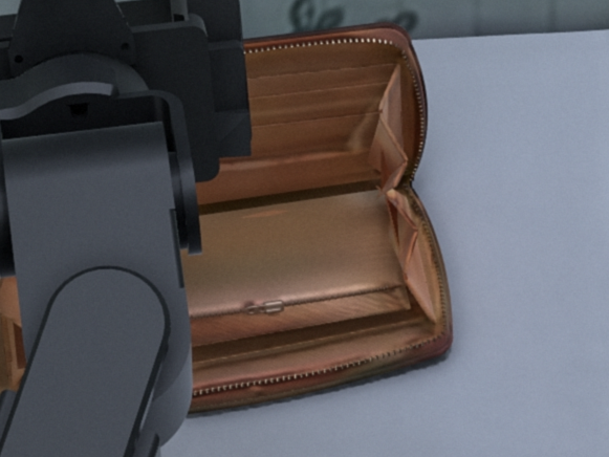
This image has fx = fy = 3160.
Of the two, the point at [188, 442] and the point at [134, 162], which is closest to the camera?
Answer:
point at [134, 162]
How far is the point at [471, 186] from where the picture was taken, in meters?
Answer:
1.40
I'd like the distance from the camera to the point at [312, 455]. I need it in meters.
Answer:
1.31
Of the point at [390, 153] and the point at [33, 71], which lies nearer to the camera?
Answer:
point at [33, 71]
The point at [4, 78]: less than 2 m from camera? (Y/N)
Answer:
Y.
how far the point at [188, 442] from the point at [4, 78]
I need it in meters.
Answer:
0.21
